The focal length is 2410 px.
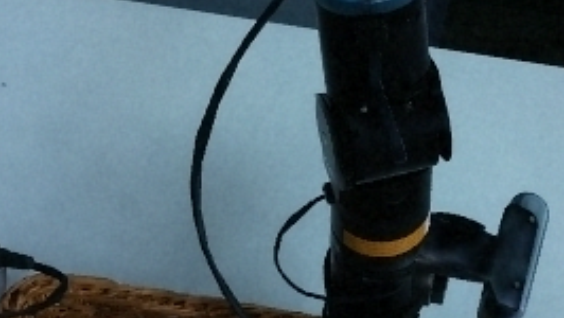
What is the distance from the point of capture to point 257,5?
77.13 inches

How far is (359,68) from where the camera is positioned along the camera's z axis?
1249 mm

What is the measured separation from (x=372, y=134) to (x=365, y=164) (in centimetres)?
1.7

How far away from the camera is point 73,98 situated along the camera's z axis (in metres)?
1.639

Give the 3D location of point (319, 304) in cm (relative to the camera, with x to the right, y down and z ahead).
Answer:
(2.4, 9.5, 157.0)

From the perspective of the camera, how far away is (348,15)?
1232mm

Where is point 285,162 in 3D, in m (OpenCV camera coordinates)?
(0.002, 0.002, 1.609)

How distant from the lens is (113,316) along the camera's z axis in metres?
1.520

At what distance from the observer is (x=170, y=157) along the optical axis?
161.7 cm

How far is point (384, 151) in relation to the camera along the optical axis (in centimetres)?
127.5

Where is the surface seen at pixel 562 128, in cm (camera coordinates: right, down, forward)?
(18.7, -2.0, 160.0)

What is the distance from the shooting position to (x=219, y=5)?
196.2cm

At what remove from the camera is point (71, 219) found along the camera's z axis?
160.7cm
